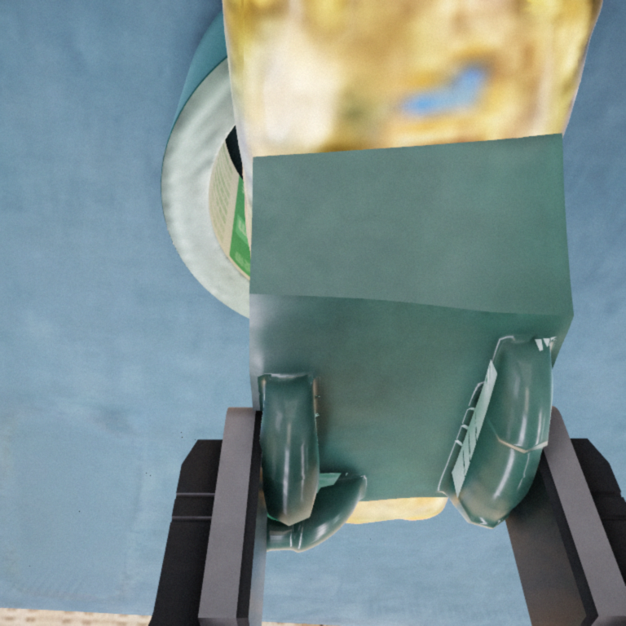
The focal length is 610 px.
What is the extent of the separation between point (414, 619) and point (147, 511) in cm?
25.0

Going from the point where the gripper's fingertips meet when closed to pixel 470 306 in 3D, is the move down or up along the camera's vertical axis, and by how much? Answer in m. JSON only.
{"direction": "up", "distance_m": 0.027}

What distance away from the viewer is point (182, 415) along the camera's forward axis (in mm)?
293

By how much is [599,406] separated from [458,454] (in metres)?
0.214

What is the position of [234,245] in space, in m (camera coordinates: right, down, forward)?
(-0.023, -0.019, 0.178)

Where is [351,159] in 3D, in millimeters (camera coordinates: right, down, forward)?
(6, -23, 93)

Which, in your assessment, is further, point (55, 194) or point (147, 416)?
point (147, 416)

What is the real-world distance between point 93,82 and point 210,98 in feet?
0.205

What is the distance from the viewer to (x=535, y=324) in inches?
3.62

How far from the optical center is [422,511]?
17.7 centimetres

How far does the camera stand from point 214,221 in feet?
0.546

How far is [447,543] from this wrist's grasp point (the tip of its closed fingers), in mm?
314

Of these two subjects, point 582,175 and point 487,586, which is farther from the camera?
point 487,586

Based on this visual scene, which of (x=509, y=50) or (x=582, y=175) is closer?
(x=509, y=50)

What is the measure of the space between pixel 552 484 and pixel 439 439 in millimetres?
22

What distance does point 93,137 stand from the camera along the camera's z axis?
193mm

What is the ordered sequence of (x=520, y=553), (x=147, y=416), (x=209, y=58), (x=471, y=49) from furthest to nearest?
1. (x=147, y=416)
2. (x=209, y=58)
3. (x=520, y=553)
4. (x=471, y=49)

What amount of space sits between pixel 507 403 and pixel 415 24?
5.5 cm

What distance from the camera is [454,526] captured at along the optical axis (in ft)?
1.236

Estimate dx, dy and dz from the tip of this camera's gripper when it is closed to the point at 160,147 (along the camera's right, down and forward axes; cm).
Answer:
(-6.2, -7.9, 8.4)

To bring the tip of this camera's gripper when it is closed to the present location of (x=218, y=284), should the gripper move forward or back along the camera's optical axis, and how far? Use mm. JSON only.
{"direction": "forward", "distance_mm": 65}

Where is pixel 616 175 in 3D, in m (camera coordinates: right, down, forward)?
(0.102, -0.046, 0.206)

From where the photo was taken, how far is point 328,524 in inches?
4.41

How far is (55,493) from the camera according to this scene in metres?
0.340

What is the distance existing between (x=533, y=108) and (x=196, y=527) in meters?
0.081

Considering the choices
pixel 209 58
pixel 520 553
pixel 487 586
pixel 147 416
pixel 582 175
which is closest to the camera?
pixel 520 553

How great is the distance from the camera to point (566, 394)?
0.946 feet
